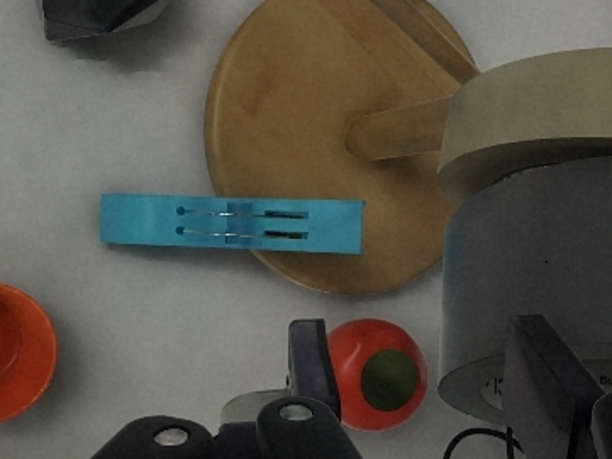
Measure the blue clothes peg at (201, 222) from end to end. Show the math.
True size ≈ 12.0 cm
Opposite edges: (100, 219), (362, 227)
Size in the image = sqrt((362 - 100)^2 + (227 - 219)^2) = 262 px
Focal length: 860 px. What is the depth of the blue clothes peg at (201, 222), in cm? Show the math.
Depth = focal length * true size / size in the image = 860 * 12.0 / 262 = 39.4 cm
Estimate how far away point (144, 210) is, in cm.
37.9
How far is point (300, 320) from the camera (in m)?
0.166
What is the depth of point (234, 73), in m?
0.407
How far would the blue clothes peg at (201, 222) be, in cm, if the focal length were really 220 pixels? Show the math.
Depth = focal length * true size / size in the image = 220 * 12.0 / 262 = 10.1 cm
